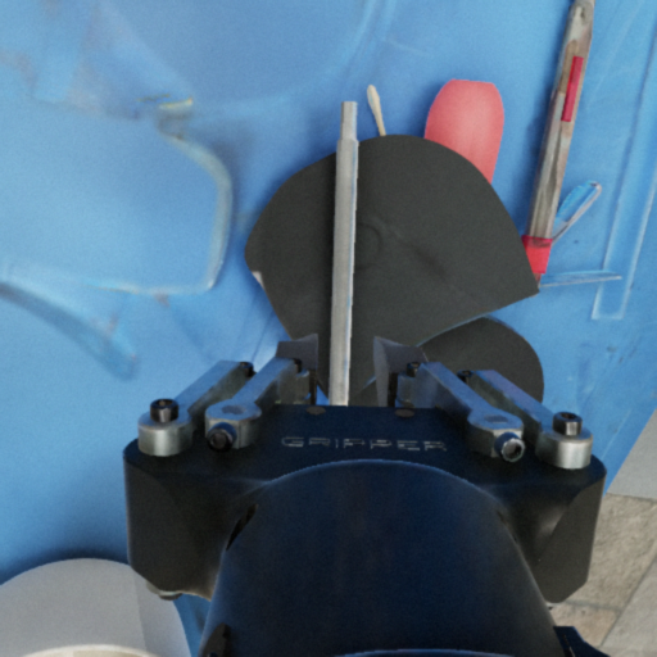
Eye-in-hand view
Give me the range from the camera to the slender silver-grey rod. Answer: I'd say 0.25 m.
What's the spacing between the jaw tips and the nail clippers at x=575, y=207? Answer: Something like 0.14 m.
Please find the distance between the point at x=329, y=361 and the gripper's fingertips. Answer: 0.03 m, roughly.
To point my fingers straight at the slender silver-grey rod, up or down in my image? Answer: The gripper should go up.
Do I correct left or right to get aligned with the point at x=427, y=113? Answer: Looks like right.
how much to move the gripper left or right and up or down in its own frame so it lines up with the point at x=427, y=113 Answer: It's 0.04 m to the right and 0.08 m up in the gripper's frame.
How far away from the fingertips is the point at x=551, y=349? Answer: Distance is 0.15 m.
